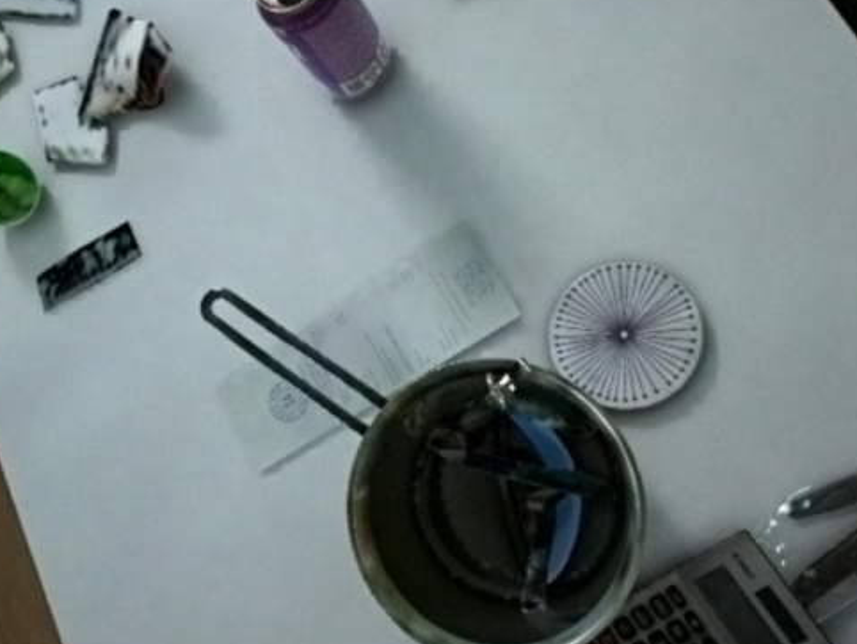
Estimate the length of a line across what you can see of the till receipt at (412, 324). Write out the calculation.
Actual span ≈ 8.5 cm
Opposite edges: (380, 276), (439, 364)
Apparent span = √((439 − 380)² + (364 − 276)²) = 106 px
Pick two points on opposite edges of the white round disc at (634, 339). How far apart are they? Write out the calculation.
Actual span ≈ 10.3 cm
Opposite edges: (567, 288), (687, 380)
Apparent span = √((687 − 567)² + (380 − 288)²) = 151 px
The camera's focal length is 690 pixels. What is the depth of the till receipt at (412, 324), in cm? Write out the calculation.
Distance = focal length × actual span ÷ apparent span = 690 × 8.5 ÷ 106 = 55.3 cm
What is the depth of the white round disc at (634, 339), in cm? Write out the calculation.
Distance = focal length × actual span ÷ apparent span = 690 × 10.3 ÷ 151 = 47.1 cm
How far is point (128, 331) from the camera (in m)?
0.601
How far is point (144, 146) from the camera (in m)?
0.619
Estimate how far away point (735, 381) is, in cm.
46.4
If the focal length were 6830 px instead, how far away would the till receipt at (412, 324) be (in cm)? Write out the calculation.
Distance = focal length × actual span ÷ apparent span = 6830 × 8.5 ÷ 106 = 547.7 cm
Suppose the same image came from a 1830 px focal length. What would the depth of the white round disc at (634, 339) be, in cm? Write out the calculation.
Distance = focal length × actual span ÷ apparent span = 1830 × 10.3 ÷ 151 = 124.8 cm
